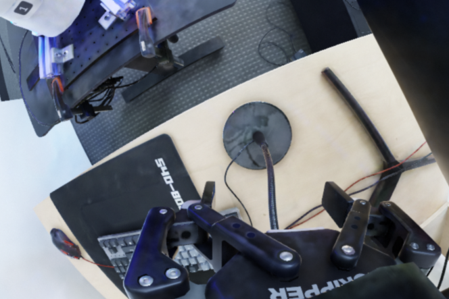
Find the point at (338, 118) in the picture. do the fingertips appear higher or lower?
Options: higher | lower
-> lower
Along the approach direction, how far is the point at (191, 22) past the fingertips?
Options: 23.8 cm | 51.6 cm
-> 23.8 cm
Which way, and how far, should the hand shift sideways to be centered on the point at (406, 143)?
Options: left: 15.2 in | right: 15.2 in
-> right: 15.2 in
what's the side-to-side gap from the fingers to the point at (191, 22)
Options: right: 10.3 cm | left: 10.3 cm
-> left: 10.3 cm
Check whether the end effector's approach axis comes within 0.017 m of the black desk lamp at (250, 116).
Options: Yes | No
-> No
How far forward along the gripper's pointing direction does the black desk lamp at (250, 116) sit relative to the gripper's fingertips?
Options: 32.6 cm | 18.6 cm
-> 18.6 cm
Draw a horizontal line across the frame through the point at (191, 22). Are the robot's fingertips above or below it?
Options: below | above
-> below
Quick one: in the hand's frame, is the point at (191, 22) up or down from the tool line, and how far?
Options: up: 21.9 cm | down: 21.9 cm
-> up: 21.9 cm
